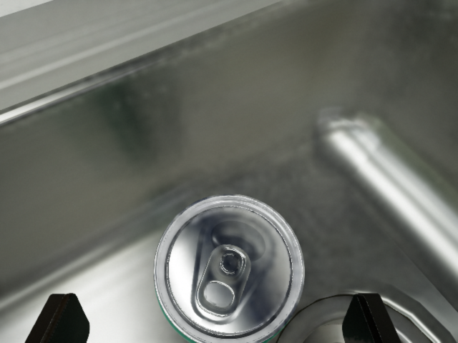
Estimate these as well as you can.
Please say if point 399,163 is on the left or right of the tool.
right

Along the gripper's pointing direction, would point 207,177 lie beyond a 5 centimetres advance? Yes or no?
yes

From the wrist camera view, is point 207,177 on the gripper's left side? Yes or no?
yes

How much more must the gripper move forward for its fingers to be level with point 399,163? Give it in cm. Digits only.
12.0

